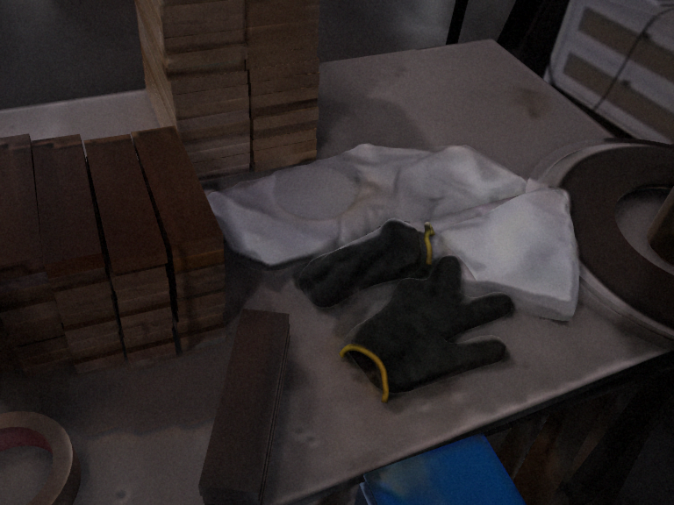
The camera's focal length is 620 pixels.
the brown block @ (237, 407) distance to camera: 20.2 inches
closest between the brown board @ (177, 218) and the crumpled grey glove @ (390, 264): the brown board
measured depth of the tape roll @ (30, 423): 20.8 inches
larger camera distance the spot at pixel (109, 204) or the spot at pixel (303, 148): the spot at pixel (303, 148)
